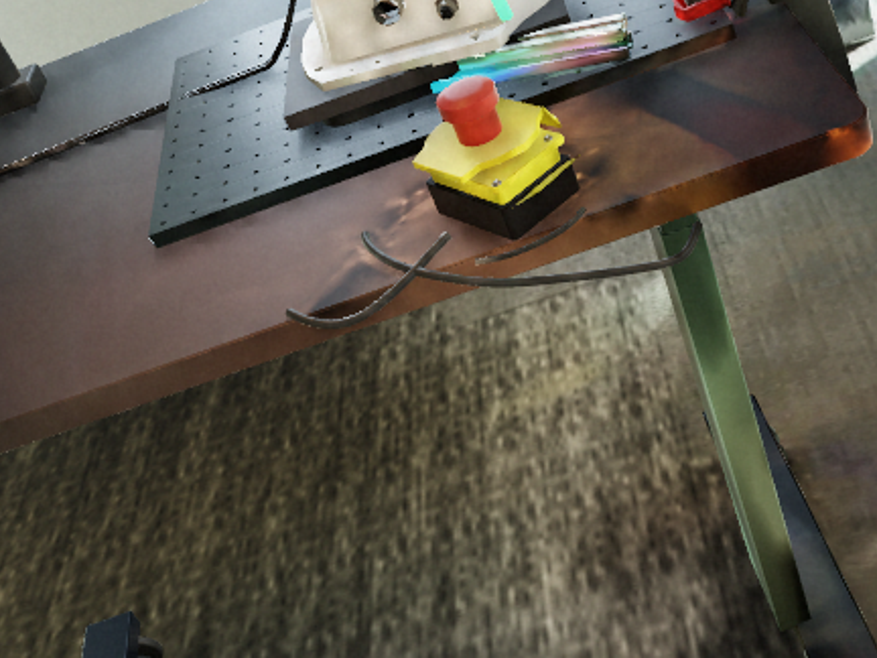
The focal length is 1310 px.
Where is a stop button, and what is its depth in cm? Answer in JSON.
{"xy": [496, 189], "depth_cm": 81.0}
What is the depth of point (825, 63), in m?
0.866
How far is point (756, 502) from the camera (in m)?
1.306
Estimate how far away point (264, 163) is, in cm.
100.8
